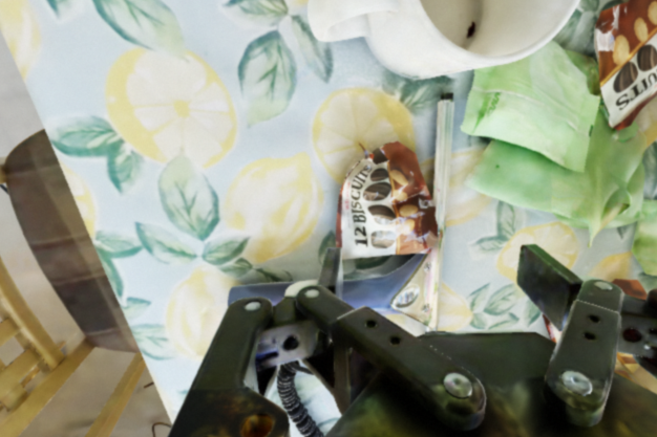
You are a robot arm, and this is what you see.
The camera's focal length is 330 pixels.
Looking at the picture, what's the actual width of the brown snack packet at column 393, row 211 in cm?
6.8 cm
If I'm looking through this camera, how far away is the chair at column 87, row 284 in cm?
52.3 cm
